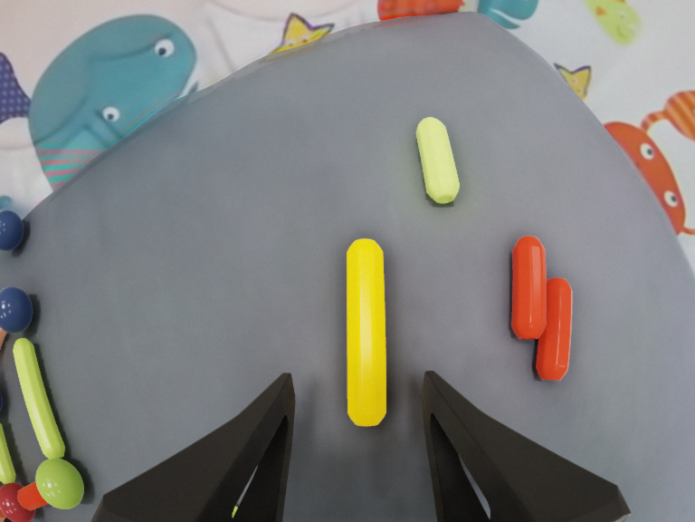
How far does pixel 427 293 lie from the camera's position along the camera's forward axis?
0.162m

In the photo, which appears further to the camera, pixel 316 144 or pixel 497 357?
pixel 316 144

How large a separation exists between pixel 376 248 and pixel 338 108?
108 mm

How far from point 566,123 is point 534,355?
181 millimetres

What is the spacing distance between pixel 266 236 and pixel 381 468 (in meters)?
0.137

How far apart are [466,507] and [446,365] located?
84 millimetres

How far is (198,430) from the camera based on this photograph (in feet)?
0.467

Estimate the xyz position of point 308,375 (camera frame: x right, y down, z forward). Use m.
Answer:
(-0.019, 0.057, 0.151)

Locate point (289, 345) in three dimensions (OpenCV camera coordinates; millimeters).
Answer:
(-29, 42, 156)

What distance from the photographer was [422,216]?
17.5 cm

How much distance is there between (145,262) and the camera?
17.0 centimetres

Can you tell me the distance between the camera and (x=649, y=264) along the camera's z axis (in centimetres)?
16.2

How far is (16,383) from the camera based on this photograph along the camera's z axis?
0.474 feet

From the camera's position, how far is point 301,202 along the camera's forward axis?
179mm

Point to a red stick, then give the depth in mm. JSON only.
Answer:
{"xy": [560, 314], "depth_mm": 138}

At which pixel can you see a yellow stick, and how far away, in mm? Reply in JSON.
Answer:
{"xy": [369, 352], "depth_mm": 137}

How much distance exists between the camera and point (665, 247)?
0.166 m

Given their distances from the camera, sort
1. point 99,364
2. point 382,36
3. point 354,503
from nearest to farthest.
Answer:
point 354,503 → point 99,364 → point 382,36

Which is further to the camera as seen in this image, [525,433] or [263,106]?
[263,106]
